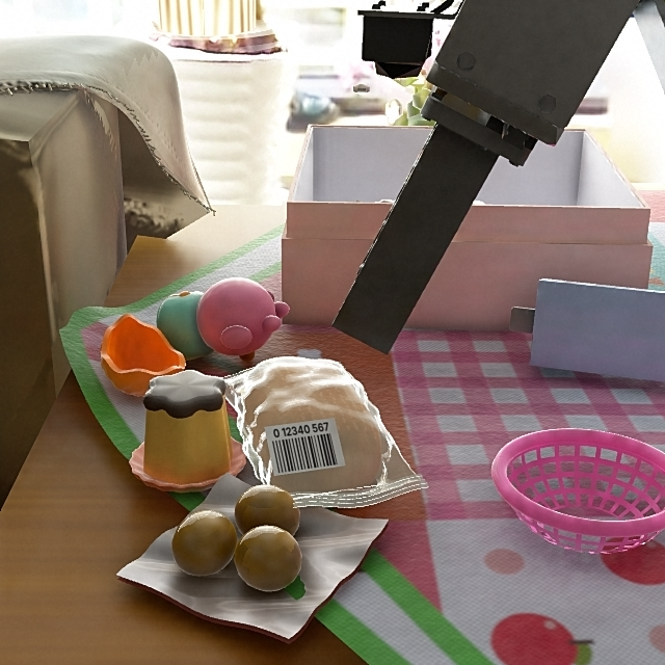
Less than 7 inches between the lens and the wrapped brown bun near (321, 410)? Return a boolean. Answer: False
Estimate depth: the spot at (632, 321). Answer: Roughly 20.6 inches
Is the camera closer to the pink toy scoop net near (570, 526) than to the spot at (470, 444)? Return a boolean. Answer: True
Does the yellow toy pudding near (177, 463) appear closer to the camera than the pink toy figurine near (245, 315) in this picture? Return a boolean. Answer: True
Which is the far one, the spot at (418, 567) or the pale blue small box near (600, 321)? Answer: The pale blue small box near (600, 321)
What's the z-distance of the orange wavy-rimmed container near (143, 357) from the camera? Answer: Roughly 20.9 inches
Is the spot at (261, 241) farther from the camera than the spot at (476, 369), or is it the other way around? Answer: The spot at (261, 241)
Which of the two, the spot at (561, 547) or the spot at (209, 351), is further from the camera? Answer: The spot at (209, 351)
